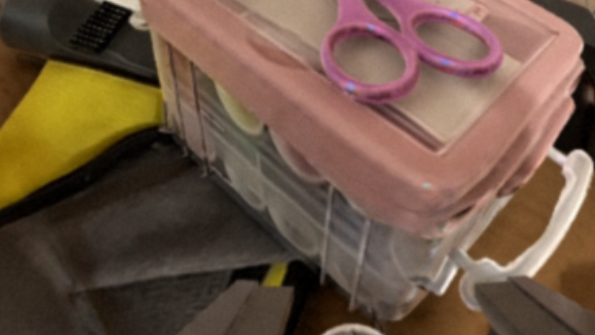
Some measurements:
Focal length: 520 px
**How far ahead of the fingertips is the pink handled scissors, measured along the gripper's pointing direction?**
It's 36 mm.

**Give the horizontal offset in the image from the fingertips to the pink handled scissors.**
Just about 6 mm left.

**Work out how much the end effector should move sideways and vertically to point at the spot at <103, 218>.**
That's 99 mm left and 11 mm up.

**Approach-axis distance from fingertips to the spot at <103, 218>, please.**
Approximately 74 mm.

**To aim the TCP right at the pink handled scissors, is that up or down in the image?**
Move up in the image.

